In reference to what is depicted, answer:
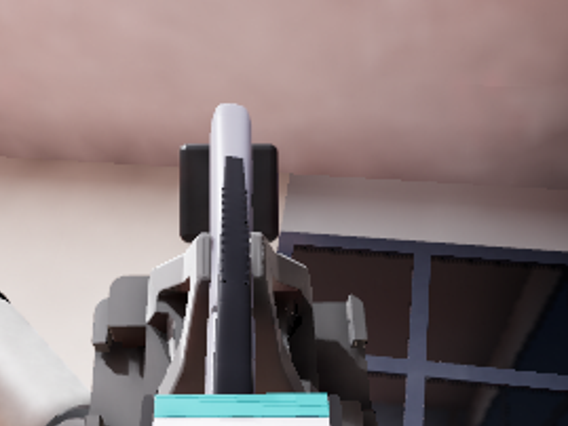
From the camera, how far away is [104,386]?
253 millimetres

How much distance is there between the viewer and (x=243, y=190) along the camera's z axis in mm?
194

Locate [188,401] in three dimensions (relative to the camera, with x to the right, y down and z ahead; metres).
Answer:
(-0.020, 0.039, 0.140)

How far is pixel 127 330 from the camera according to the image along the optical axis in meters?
0.247

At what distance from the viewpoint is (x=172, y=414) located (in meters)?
0.138

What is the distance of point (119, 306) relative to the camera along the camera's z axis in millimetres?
247

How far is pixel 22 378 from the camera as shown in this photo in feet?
1.282

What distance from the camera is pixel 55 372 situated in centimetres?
40.0

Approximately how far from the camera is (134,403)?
0.821 feet

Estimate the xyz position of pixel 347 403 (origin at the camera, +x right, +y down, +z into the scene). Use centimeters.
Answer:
(2.0, 6.5, 23.4)

